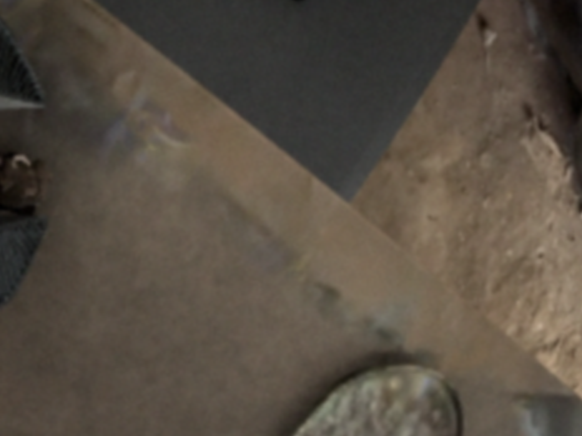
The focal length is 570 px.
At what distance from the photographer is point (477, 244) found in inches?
44.79

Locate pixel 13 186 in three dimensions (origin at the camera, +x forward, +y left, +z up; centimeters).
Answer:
(16.8, 9.0, 0.8)

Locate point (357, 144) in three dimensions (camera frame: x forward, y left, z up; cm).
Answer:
(69.1, -8.3, 9.0)

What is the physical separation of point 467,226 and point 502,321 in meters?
0.25

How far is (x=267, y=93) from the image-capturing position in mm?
640

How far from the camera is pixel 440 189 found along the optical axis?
1084 mm

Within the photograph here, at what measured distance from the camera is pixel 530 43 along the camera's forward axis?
1156 mm

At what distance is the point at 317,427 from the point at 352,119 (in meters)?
0.49

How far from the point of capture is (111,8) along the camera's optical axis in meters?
0.56

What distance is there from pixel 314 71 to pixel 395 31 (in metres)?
0.13

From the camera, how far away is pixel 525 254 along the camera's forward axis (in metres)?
1.20

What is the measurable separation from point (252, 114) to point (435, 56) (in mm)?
278

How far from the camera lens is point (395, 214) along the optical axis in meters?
1.05

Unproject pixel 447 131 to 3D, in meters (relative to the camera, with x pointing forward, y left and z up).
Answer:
(1.079, -0.311, 0.163)

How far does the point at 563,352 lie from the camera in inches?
51.09

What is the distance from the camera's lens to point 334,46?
2.192 feet
